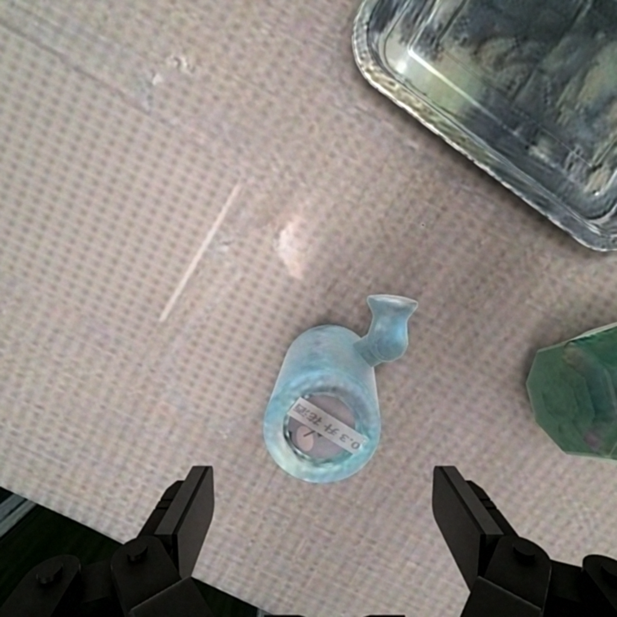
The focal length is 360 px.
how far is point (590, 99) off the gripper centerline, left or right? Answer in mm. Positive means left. -197
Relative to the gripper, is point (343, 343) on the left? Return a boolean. False
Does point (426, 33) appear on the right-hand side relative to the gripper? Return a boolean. True
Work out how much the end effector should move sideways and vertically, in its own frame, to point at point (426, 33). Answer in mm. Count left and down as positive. (-76, -245)
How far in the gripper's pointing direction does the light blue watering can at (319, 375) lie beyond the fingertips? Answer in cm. 4.7
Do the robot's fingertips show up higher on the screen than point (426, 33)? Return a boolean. False
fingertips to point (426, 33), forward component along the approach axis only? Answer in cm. 13.8
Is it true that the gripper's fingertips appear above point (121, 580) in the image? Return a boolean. True
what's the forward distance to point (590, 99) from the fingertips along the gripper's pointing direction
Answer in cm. 14.0
